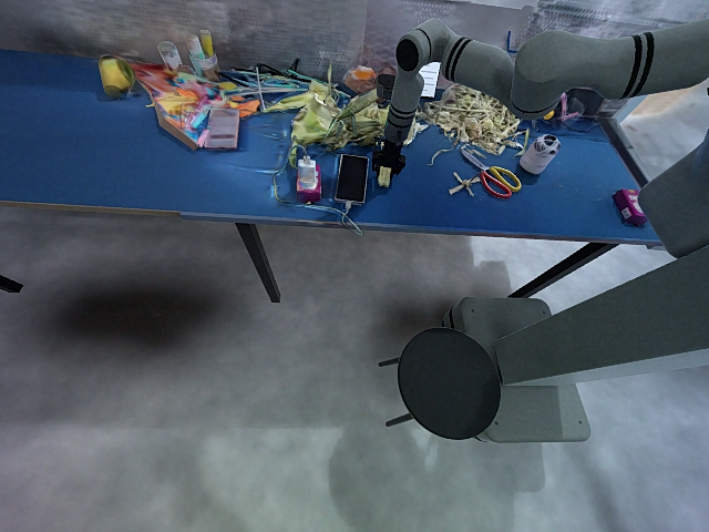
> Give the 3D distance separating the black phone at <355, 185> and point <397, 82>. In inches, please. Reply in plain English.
The real-world distance between the black phone at <355, 185> and point <397, 82> is approximately 10.6 inches.
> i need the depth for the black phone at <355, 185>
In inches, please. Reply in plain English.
By my estimate, the black phone at <355, 185> is 30.0 inches from the camera.
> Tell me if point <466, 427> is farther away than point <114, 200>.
Yes
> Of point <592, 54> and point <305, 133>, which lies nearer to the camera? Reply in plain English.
Of point <592, 54> and point <305, 133>, the camera is closer to point <592, 54>.
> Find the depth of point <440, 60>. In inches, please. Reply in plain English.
From where the picture was taken, point <440, 60> is about 19.3 inches away.
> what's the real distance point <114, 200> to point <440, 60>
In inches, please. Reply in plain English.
Straight-line distance, point <114, 200> to point <440, 60>: 30.5 inches.
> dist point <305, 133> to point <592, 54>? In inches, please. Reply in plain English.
A straight line from point <305, 133> to point <592, 54> would be 25.7 inches long.
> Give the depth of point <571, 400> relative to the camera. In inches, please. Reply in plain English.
The z-distance from the camera to point <571, 400> is 40.5 inches.
